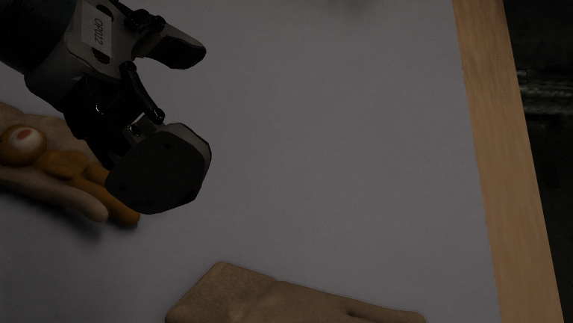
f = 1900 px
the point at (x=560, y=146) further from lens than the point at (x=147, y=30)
yes

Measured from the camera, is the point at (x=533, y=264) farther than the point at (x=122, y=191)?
yes

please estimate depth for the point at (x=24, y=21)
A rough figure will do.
104 centimeters

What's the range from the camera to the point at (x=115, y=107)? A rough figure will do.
106 centimeters

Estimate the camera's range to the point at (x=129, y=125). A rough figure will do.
105 centimeters

